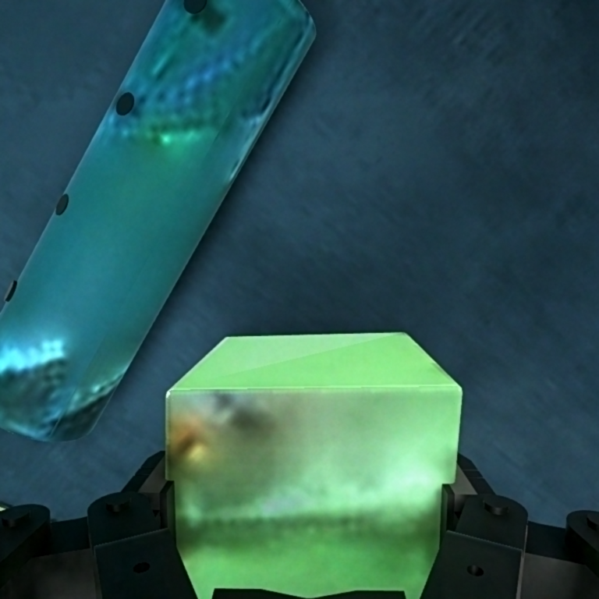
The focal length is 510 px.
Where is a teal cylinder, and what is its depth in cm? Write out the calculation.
Location: (125, 274)
Opposite edges: (75, 171), (198, 241)
Size in pixels = √((198 - 75)² + (241 - 171)²) = 142 px
True size ≈ 4.5 cm
Distance = focal length × true size / size in pixels = 510 × 4.5 / 142 = 16.2 cm
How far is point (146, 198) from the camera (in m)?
0.157
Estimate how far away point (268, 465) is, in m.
0.117
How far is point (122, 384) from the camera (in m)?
0.212
